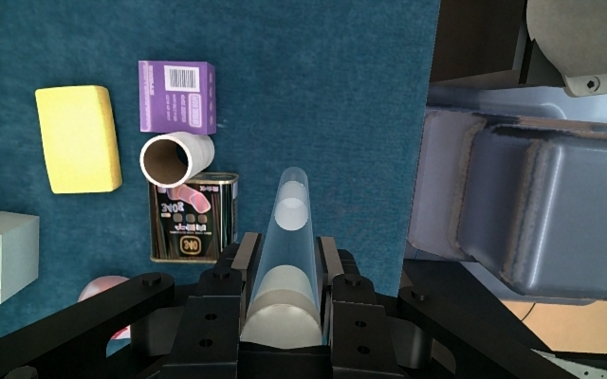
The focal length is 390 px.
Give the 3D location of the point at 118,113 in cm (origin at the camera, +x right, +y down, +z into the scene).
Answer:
(-20.5, -8.4, 42.9)

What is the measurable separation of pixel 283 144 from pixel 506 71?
27.4cm

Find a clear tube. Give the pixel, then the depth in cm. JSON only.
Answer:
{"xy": [294, 270], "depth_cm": 11.7}

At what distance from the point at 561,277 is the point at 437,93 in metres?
0.42

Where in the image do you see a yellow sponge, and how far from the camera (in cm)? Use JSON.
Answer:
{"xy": [89, 139], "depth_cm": 40.0}

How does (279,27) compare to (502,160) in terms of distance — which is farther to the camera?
(502,160)

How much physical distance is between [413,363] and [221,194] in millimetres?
320

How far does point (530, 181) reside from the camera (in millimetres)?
453

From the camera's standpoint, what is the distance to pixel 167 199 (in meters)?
0.40

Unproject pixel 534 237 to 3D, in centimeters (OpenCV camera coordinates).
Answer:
(27.1, 5.6, 45.6)

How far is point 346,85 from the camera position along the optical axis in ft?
1.41

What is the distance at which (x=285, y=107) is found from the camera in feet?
1.42

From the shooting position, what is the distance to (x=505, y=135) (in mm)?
519

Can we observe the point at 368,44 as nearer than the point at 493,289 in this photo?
Yes

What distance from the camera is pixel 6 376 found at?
6.9 cm

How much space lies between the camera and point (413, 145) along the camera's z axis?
44.4 centimetres

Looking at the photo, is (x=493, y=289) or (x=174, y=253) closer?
(x=174, y=253)

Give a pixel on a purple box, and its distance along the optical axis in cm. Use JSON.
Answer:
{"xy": [180, 88], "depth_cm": 38.2}

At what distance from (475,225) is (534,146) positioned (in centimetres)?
16.0

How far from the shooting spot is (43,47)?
413 mm

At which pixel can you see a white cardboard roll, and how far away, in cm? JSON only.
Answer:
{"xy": [200, 148], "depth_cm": 38.2}
